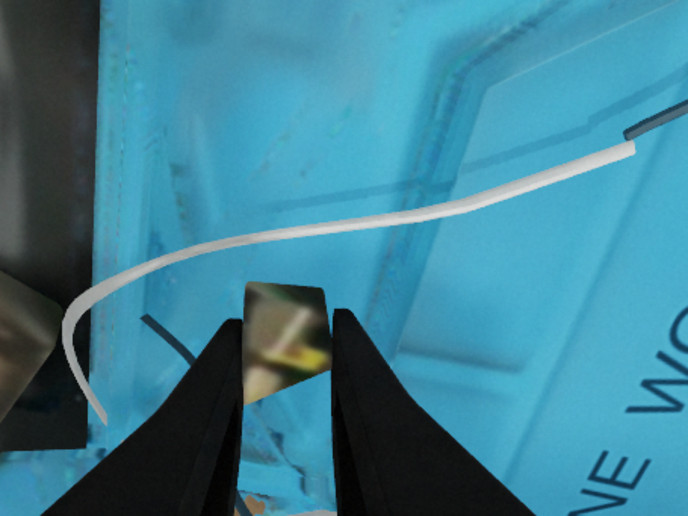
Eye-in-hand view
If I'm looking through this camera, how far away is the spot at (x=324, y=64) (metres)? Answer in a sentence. In camera coordinates, the spot at (x=324, y=64) has a depth of 0.094m.
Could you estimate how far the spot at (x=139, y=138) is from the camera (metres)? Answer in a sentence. The spot at (x=139, y=138) sits 0.095m from the camera.
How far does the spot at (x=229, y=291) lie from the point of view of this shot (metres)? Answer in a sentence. The spot at (x=229, y=291) lies at roughly 0.113m from the camera.
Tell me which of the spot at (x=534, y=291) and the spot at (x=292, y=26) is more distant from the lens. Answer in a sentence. Given the spot at (x=534, y=291) and the spot at (x=292, y=26), the farther one from the lens is the spot at (x=534, y=291).
